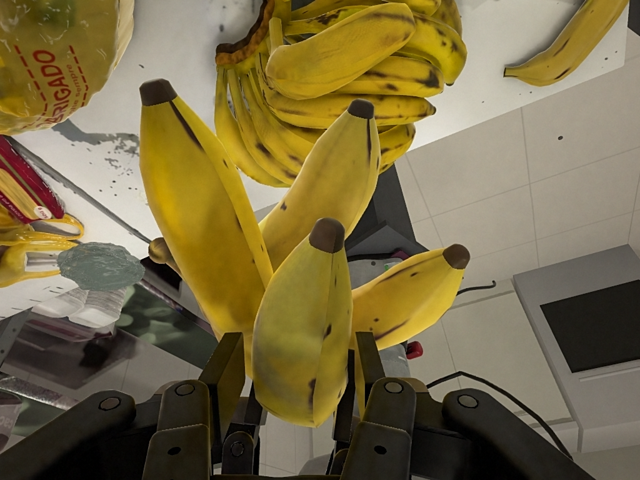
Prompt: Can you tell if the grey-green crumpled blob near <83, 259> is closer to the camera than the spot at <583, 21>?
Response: no

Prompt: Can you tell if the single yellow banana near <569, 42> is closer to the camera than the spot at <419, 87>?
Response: no

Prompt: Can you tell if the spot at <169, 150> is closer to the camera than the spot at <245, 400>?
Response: yes

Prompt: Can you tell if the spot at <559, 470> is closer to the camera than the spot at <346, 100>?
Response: yes

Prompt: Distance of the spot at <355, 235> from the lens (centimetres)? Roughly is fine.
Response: 76

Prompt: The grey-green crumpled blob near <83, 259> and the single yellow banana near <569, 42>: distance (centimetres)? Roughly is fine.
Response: 69

